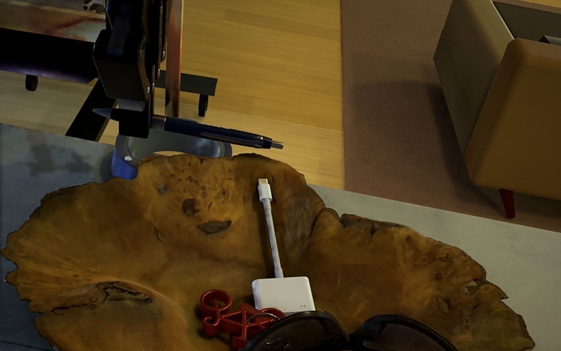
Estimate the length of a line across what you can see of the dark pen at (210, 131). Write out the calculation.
Physical span ≈ 10.0 cm
Edge pixels: (149, 120), (283, 146)
Span in the image = √((283 − 149)² + (146 − 120)²) = 136 px
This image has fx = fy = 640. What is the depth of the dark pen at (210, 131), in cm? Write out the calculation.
Depth = focal length × physical span ÷ span in the image = 640 × 10.0 ÷ 136 = 47.1 cm
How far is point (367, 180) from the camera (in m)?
1.949
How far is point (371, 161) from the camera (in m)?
2.040
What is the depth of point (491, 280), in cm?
49.0
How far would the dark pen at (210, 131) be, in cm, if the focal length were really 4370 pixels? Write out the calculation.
Depth = focal length × physical span ÷ span in the image = 4370 × 10.0 ÷ 136 = 321.3 cm
